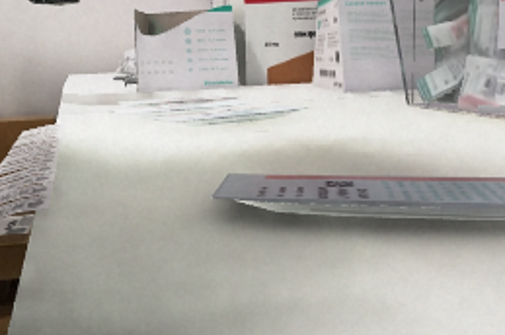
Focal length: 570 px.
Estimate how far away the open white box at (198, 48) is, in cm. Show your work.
Actual size: about 14.2 cm
Opposite edges: (136, 50), (235, 47)
Size in the image = sqrt((235 - 136)^2 + (50 - 47)^2) = 99 px
Distance = focal length * actual size / size in the image = 570 * 14.2 / 99 = 81.8 cm
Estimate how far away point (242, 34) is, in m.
0.871
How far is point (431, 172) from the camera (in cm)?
24.9
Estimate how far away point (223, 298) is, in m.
0.131
